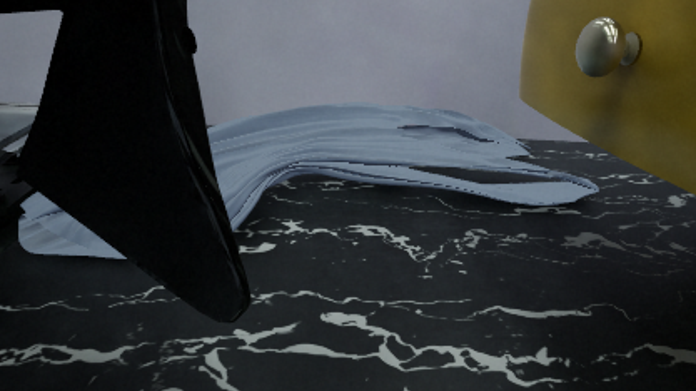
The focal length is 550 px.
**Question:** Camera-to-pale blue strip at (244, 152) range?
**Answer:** 40.8 centimetres from the camera.

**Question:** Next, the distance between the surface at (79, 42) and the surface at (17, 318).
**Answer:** Best guess: 17.1 centimetres.

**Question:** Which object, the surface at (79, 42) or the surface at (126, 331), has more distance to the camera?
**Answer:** The surface at (126, 331), it's more distant.

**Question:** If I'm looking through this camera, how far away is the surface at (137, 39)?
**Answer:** Somewhere near 13.9 centimetres.

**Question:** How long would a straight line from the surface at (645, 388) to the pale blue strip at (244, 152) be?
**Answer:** roughly 29.8 centimetres

